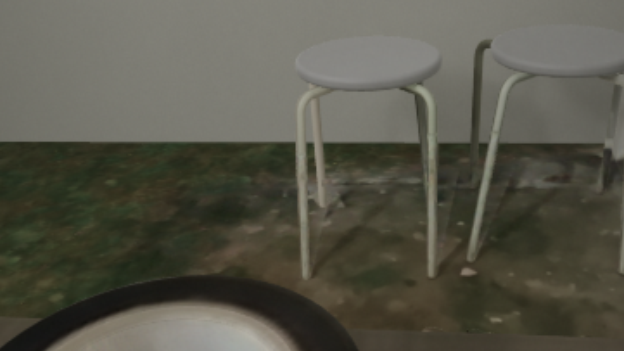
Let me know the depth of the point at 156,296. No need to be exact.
12 cm.
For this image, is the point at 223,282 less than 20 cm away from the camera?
Yes.
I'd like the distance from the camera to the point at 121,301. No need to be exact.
12 cm.
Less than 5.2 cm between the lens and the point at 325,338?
No.
